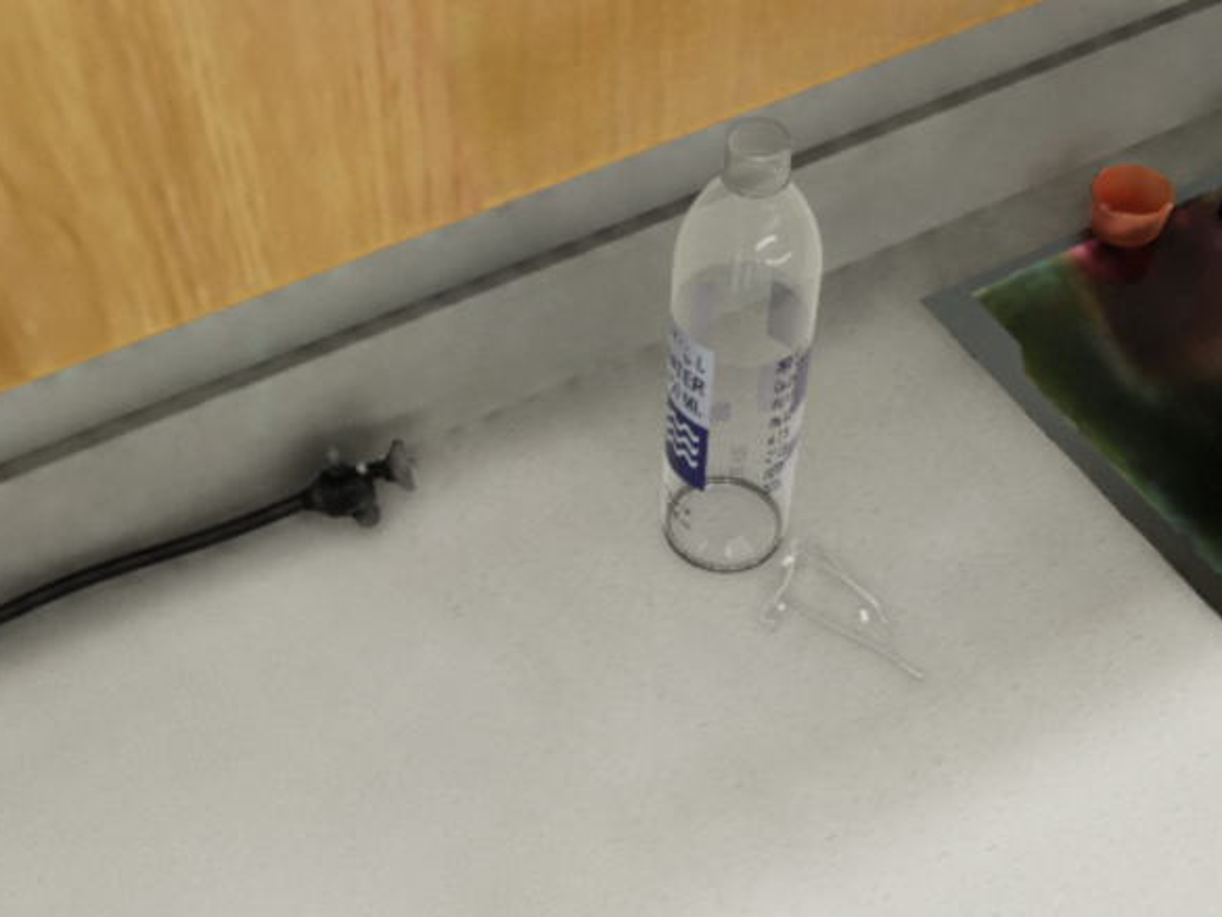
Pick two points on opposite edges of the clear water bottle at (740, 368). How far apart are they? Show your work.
Real span ≈ 7.2 cm
Edges: (668, 361), (807, 376)
Span in the image = sqrt((807 - 668)^2 + (376 - 361)^2) = 140 px
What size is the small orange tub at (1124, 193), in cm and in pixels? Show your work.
Real span ≈ 5.1 cm
Edges: (1090, 206), (1171, 206)
Span in the image = 1171 - 1090 = 81 px
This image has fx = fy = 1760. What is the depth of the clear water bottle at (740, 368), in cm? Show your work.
Distance = focal length * real span / span in the image = 1760 * 7.2 / 140 = 90.5 cm
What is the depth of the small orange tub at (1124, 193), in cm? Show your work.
Distance = focal length * real span / span in the image = 1760 * 5.1 / 81 = 110.8 cm
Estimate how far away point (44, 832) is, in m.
0.91
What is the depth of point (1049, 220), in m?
1.19
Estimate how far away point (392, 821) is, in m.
0.91
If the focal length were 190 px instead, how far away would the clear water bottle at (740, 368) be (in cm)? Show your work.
Distance = focal length * real span / span in the image = 190 * 7.2 / 140 = 9.8 cm
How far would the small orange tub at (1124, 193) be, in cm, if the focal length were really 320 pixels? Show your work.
Distance = focal length * real span / span in the image = 320 * 5.1 / 81 = 20.1 cm
